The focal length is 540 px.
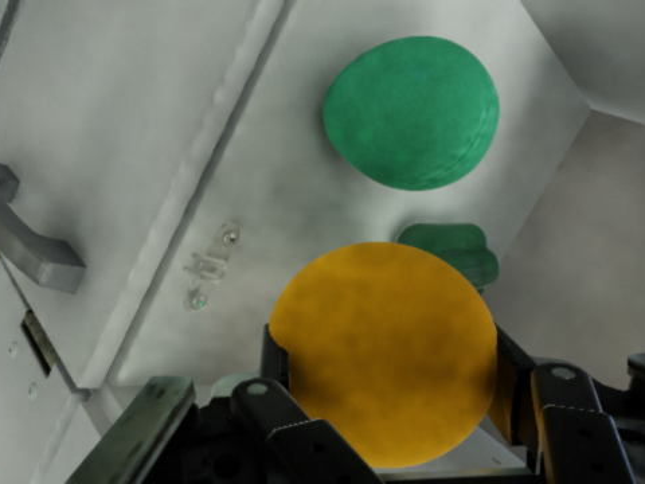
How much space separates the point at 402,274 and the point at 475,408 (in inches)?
1.46

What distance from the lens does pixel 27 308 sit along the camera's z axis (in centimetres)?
25.6

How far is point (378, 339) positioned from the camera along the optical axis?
130 mm

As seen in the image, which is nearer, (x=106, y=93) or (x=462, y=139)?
(x=462, y=139)

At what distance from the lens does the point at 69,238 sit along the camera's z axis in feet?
0.79

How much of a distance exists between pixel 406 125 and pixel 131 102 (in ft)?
0.40

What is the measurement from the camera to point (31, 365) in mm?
241

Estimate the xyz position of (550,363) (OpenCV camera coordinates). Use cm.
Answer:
(5.2, 2.8, 12.9)

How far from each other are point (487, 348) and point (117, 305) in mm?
140

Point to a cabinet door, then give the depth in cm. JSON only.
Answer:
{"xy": [97, 172], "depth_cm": 23.7}

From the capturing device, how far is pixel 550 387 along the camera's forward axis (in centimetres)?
11.8

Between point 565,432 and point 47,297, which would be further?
point 47,297

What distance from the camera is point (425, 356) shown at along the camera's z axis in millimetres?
129

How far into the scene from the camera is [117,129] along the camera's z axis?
233 mm

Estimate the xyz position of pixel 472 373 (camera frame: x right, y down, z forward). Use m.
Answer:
(0.036, 0.032, 0.134)

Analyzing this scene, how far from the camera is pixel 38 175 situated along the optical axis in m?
0.27

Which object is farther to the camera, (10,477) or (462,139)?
(10,477)

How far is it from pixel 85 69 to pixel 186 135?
0.10m

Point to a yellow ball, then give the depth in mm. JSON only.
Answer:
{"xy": [389, 321], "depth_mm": 131}
